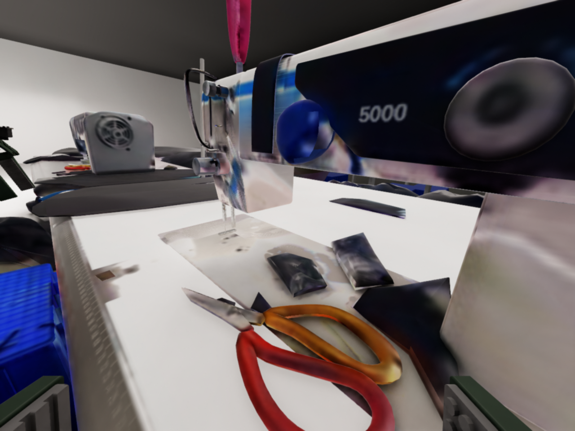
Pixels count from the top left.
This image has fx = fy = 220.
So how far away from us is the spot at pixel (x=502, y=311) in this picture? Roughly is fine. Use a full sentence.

The depth at the spot at pixel (x=502, y=311) is 13 cm.

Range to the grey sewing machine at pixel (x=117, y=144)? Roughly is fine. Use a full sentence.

Measured from the camera, the grey sewing machine at pixel (x=117, y=144) is 76 cm away.

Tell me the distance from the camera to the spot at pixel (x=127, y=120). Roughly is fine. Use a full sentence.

The spot at pixel (x=127, y=120) appears at a camera distance of 77 cm.

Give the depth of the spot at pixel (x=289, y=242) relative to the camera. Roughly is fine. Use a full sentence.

From the lens, the spot at pixel (x=289, y=242) is about 36 cm away.

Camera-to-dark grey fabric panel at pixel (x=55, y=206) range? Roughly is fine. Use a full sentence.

The range from the camera to the dark grey fabric panel at pixel (x=55, y=206) is 46 cm.

